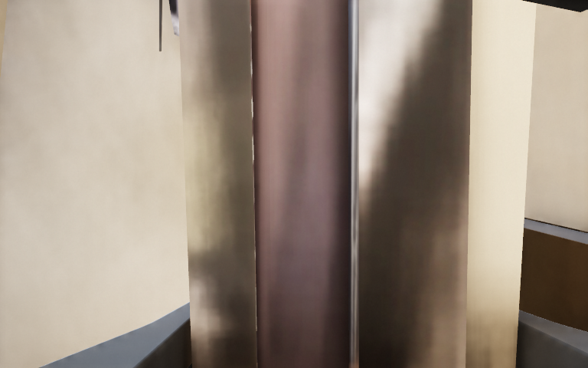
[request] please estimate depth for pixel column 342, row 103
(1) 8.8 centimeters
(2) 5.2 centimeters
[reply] 1
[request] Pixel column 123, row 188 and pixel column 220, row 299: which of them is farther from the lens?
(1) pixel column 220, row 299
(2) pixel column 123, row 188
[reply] 2
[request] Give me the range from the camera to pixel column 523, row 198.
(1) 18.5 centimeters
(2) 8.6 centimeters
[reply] 2
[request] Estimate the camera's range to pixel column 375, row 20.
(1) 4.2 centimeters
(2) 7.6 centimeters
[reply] 2
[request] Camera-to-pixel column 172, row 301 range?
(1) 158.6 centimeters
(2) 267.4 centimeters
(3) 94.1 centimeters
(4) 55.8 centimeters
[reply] 4
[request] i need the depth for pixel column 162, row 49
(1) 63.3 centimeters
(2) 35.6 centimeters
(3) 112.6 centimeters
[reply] 1
